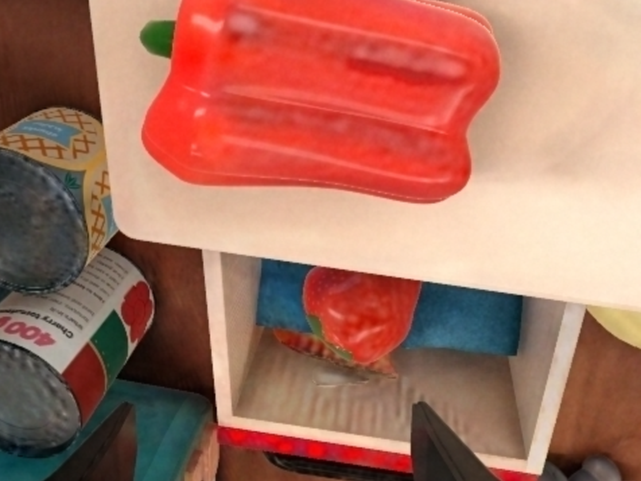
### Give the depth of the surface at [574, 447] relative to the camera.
Roughly 0.318 m.

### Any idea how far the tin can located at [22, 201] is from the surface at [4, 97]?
I'd say 0.067 m.

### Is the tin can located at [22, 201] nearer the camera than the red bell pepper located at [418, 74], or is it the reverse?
The red bell pepper is closest.

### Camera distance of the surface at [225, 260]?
It's about 0.196 m away.

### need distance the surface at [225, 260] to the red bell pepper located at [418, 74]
roughly 0.110 m

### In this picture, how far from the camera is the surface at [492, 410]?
It's roughly 0.231 m from the lens.

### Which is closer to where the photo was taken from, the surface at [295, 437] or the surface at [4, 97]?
Pretty sure it's the surface at [295, 437].

